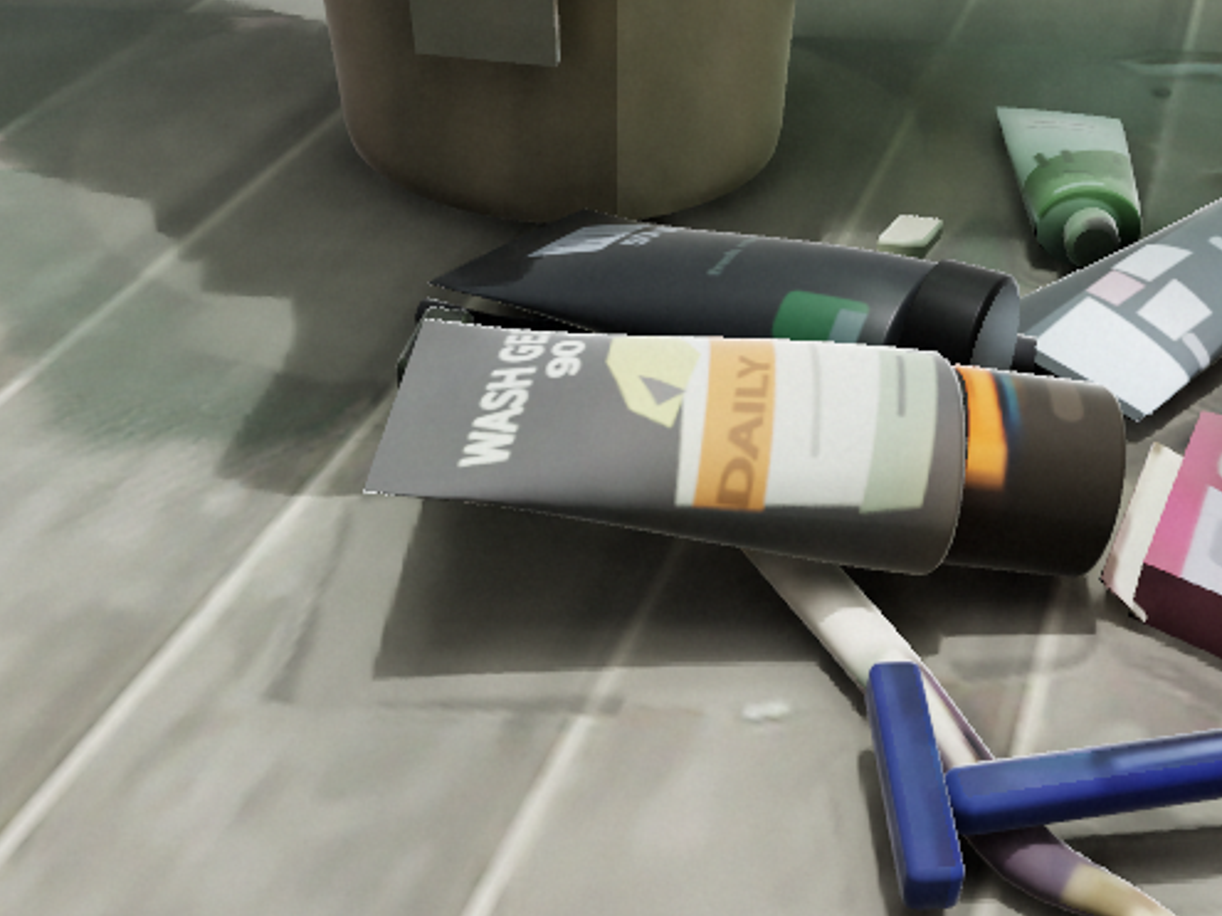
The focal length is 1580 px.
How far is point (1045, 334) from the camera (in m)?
0.320
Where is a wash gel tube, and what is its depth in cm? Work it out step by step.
Position in the image: (675, 416)
Opposite edges: (397, 397), (965, 468)
Size in pixels = sqrt((965 - 397)^2 + (468 - 397)^2) = 572 px
True size: about 8.8 cm
Depth = focal length * true size / size in pixels = 1580 * 8.8 / 572 = 24.3 cm
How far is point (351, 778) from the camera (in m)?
0.228
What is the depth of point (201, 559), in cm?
26.1
